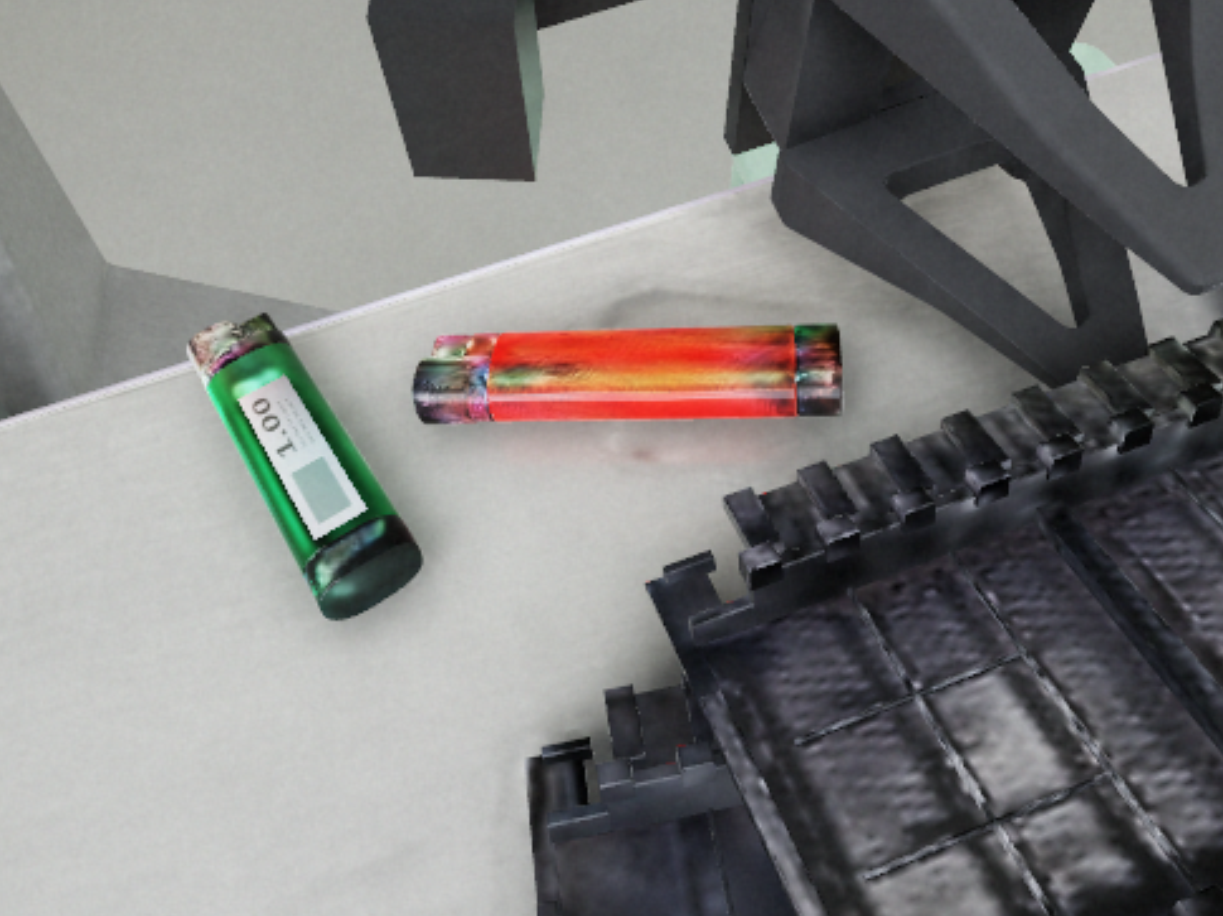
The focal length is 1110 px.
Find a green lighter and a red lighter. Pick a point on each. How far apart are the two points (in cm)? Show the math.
Green lighter: pixel (356, 516), depth: about 20.0 cm
Red lighter: pixel (591, 374), depth: about 21.9 cm
Difference in the image plane: about 4.9 cm
Depth difference = 21.9 - 20.0 = 1.9 cm
Straight-line distance = sqrt(difference in the image plane^2 + depth difference^2) = sqrt(4.9^2 + 1.9^2) = 5.3 cm
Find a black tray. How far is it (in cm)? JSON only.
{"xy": [1171, 902], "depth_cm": 13.2}
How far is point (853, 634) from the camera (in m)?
0.163
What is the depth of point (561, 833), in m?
0.164
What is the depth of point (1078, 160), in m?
0.166
